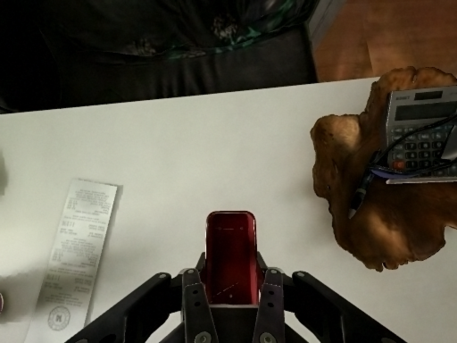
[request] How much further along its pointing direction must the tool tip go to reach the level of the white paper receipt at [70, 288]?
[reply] 7.3 cm.
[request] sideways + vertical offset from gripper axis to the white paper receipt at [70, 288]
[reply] 24.5 cm left / 7.2 cm down.
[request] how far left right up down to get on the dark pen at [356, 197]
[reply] 18.8 cm right / 6.5 cm up.
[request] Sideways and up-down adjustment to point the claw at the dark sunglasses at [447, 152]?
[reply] 31.4 cm right / 13.0 cm up.
